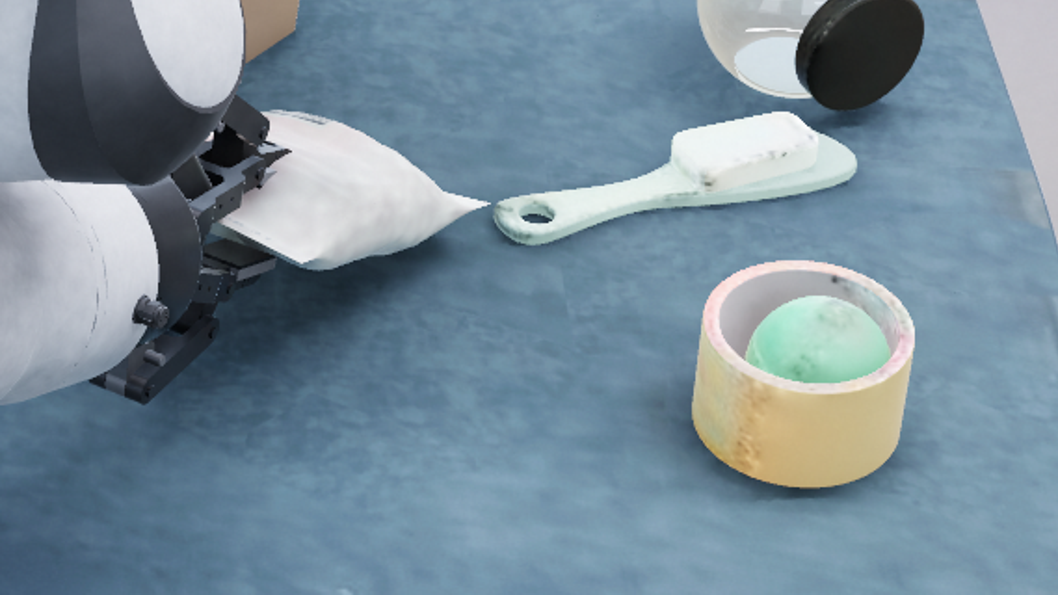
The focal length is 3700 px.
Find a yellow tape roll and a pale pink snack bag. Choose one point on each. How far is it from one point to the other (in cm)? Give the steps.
Yellow tape roll: at (859, 419), depth ≈ 148.9 cm
Pale pink snack bag: at (343, 168), depth ≈ 152.3 cm
Difference across the image ≈ 23.4 cm
Depth difference = 152.3 − 148.9 = 3.4 cm
Distance = √(difference across the image² + depth difference²) = √(23.4² + 3.4²) = 23.6 cm
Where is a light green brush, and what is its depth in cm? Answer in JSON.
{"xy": [722, 175], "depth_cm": 164.6}
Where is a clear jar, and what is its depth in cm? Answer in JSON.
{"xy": [752, 41], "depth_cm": 169.2}
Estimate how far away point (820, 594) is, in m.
1.456
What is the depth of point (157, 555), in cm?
144.5
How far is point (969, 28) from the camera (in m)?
1.785
